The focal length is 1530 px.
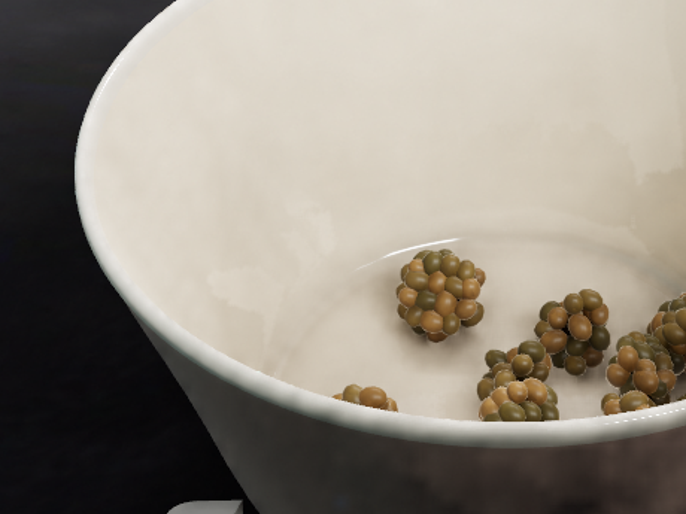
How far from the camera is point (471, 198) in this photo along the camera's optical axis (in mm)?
307

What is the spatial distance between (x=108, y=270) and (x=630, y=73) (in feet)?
0.393

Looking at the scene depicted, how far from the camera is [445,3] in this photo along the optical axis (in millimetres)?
290

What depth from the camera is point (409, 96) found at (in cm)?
29.6

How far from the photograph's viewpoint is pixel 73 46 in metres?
0.388

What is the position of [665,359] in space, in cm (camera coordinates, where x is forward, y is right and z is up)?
(26.8, 5.7, -1.8)

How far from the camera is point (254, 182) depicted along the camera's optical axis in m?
0.283

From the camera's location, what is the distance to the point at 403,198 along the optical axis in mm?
305

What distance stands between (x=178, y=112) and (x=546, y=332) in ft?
0.255

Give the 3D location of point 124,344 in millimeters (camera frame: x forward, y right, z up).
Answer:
(308, -43, -17)

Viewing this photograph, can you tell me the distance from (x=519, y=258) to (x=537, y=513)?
0.107 m

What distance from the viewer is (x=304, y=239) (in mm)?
295

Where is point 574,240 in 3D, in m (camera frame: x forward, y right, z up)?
(0.306, 0.047, 0.003)

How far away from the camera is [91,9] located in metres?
0.401

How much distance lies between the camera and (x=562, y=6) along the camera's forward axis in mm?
288
